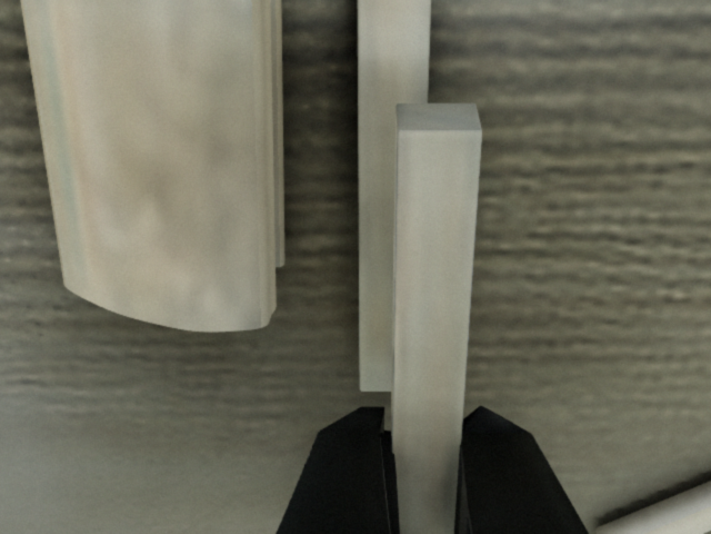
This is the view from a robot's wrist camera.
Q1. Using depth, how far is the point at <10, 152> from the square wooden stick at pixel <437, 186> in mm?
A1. 77 mm.

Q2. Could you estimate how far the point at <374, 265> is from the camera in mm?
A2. 147 mm.

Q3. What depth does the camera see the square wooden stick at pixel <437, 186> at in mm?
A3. 112 mm.

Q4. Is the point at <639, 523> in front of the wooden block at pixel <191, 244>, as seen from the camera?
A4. No.

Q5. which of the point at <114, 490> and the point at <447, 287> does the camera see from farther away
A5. The point at <114, 490>.

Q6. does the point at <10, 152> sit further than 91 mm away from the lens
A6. Yes.

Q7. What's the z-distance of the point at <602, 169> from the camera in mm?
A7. 149 mm.

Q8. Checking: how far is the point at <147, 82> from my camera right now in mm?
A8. 114 mm.

